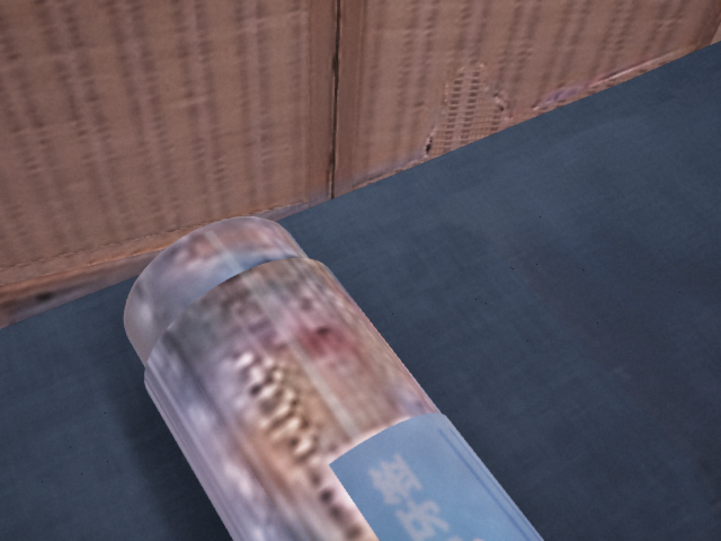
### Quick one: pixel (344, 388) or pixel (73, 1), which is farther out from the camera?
pixel (73, 1)

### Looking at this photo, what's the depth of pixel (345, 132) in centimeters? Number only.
100.5

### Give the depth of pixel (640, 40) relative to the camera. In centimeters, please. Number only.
97.7

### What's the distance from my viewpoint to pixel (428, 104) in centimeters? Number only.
100.3

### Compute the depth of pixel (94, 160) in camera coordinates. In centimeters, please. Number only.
91.0

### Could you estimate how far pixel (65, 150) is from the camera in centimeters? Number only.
88.4

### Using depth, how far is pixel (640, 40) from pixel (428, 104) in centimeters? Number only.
28.0

